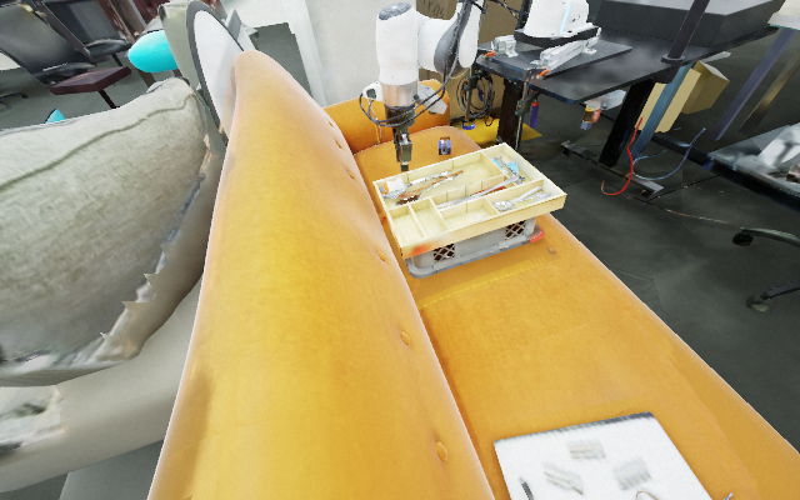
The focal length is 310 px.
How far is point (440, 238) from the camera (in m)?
0.755
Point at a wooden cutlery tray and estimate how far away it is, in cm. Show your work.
Position in the image: (420, 228)
Endpoints: (391, 232), (549, 180)
Size in pixels = √((549 - 391)² + (232 - 180)²) = 166 px
Physical size ≈ 45.3 cm
Depth = focal length × physical size / size in pixels = 310 × 45.3 / 166 = 84.6 cm
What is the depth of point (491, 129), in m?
2.280
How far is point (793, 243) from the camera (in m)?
1.204
